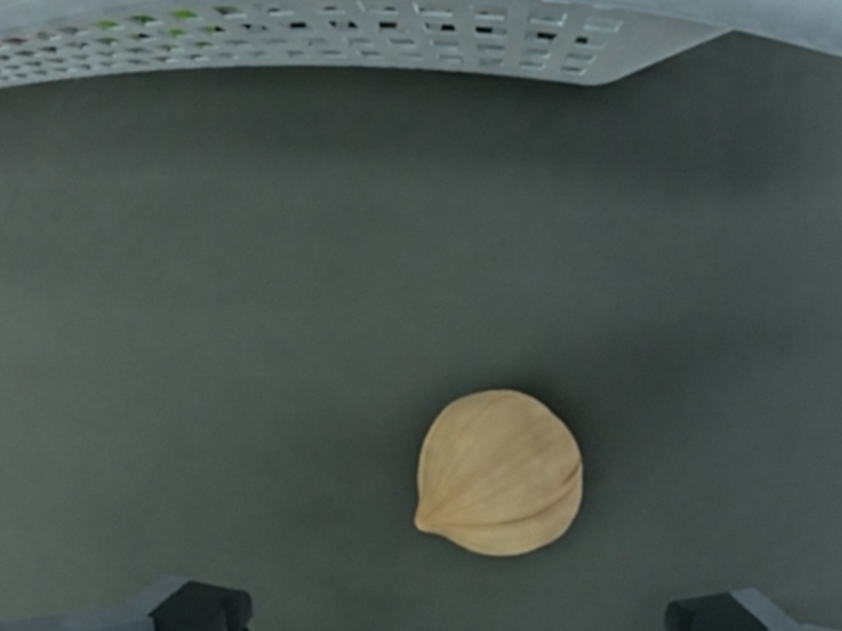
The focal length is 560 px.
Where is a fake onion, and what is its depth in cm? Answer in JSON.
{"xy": [516, 493], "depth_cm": 11.4}
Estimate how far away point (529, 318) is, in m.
0.156
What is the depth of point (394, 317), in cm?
15.8
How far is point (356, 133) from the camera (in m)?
0.162
